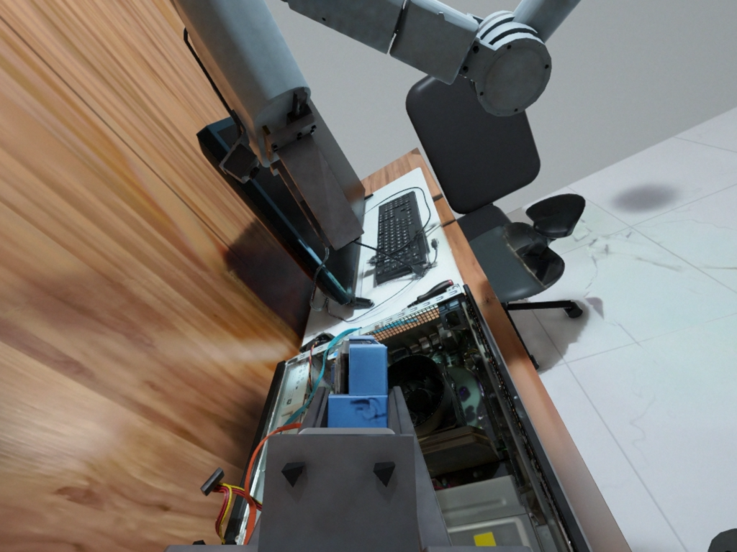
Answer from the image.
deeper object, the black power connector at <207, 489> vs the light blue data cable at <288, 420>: light blue data cable
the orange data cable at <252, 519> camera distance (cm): 31.9
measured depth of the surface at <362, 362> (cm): 15.3
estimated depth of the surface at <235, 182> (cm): 51.9
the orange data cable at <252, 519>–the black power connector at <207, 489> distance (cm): 6.1
